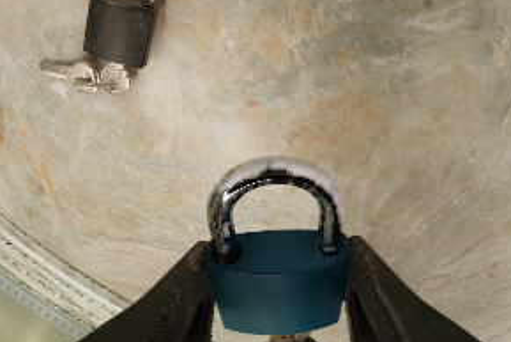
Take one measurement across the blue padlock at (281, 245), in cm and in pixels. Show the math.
Real size: about 3.6 cm
Opposite edges: (206, 245), (350, 245)
Apparent size = 350 - 206 = 144 px
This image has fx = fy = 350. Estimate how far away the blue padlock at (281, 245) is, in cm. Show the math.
Distance from the camera = focal length * real size / apparent size = 350 * 3.6 / 144 = 8.8 cm
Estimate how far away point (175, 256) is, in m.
0.219
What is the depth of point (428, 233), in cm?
20.5
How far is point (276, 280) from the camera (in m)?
0.080
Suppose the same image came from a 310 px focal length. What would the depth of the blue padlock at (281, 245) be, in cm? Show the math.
Distance from the camera = focal length * real size / apparent size = 310 * 3.6 / 144 = 7.8 cm
